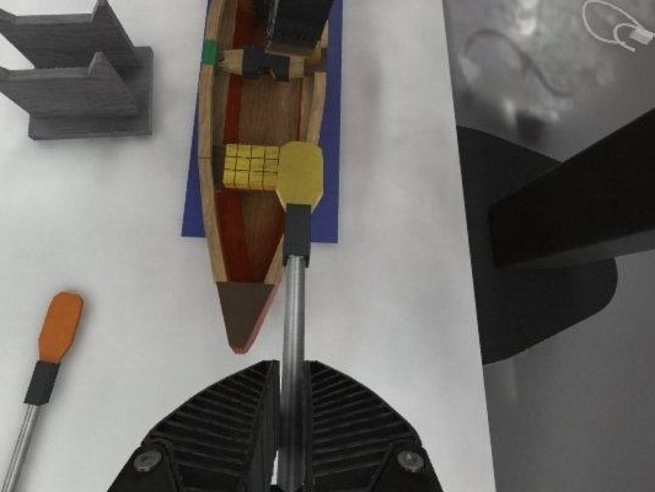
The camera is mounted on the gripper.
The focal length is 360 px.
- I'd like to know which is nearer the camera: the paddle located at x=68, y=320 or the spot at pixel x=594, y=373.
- It's the paddle located at x=68, y=320.
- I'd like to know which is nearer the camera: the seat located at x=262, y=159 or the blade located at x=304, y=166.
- It's the blade.
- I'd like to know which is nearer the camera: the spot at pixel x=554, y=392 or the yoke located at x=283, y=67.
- It's the yoke located at x=283, y=67.
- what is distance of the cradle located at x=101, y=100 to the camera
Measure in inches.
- Roughly 10.9 inches from the viewpoint.
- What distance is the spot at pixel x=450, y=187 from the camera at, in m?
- 0.322 meters from the camera.
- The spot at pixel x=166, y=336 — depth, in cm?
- I'd say 27.6 centimeters.
